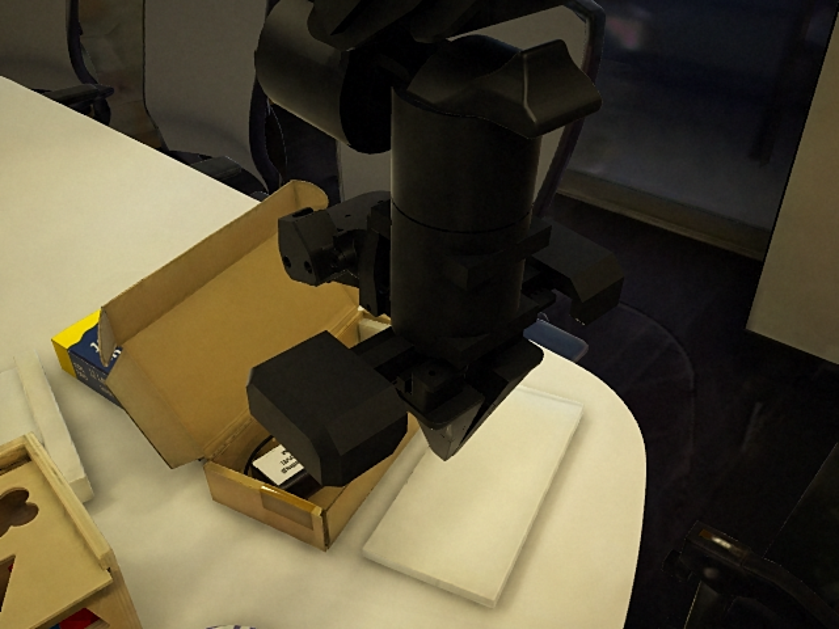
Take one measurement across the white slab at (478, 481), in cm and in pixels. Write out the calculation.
Physical span ≈ 11.5 cm
Edge pixels: (422, 456), (538, 509)
Span in the image = √((538 - 422)² + (509 - 456)²) = 128 px
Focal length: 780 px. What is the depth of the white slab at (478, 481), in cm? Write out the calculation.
Depth = focal length · physical span / span in the image = 780 · 11.5 / 128 = 70.1 cm
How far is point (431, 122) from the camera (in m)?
0.266
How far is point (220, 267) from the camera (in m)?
0.725
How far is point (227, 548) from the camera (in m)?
0.643
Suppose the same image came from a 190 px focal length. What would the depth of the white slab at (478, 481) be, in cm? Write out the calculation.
Depth = focal length · physical span / span in the image = 190 · 11.5 / 128 = 17.1 cm
